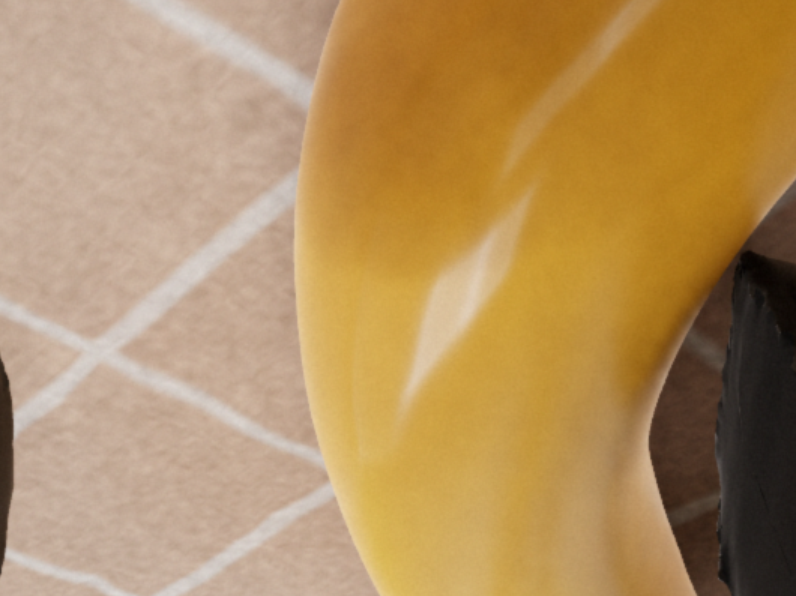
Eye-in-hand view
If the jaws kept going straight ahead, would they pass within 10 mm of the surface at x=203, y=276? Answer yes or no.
no
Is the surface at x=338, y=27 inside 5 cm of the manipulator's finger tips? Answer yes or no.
yes
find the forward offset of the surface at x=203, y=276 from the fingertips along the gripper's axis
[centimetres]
3.4 cm along the approach axis.
